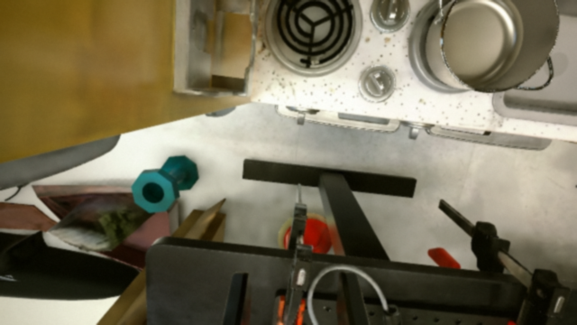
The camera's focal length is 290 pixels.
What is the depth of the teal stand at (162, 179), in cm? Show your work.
Physical span ≈ 11.3 cm
Edges: (152, 168), (179, 197)
Span in the image = √((179 − 152)² + (197 − 168)²) = 40 px
Depth = focal length × physical span / span in the image = 290 × 11.3 / 40 = 81.9 cm
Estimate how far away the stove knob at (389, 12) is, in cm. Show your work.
Physical span ≈ 3.4 cm
Edges: (377, 12), (403, 12)
Span in the image = 403 − 377 = 26 px
Depth = focal length × physical span / span in the image = 290 × 3.4 / 26 = 37.9 cm
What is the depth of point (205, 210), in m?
1.088
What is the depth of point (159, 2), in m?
0.127
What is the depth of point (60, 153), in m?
0.137
